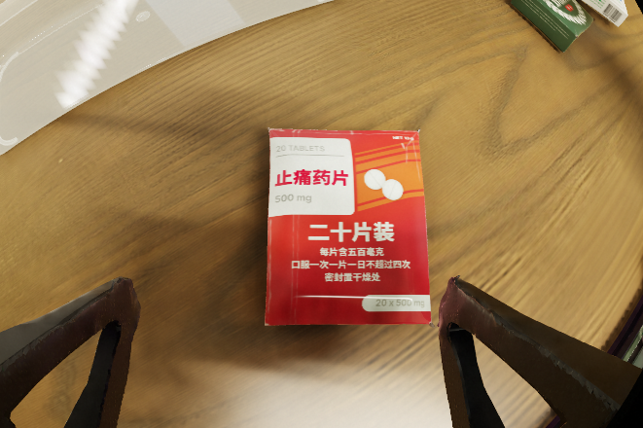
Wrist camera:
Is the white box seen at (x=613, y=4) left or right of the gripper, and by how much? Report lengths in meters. right 0.33
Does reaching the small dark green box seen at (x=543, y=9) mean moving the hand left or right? right
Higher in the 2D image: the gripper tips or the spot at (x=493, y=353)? the gripper tips
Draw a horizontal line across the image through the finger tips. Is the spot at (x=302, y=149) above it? yes
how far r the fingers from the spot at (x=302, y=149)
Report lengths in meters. 0.07
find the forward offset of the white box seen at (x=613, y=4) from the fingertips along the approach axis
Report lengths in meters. 0.20
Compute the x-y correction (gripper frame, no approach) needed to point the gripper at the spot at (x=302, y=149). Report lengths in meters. right 0.01 and up 0.02
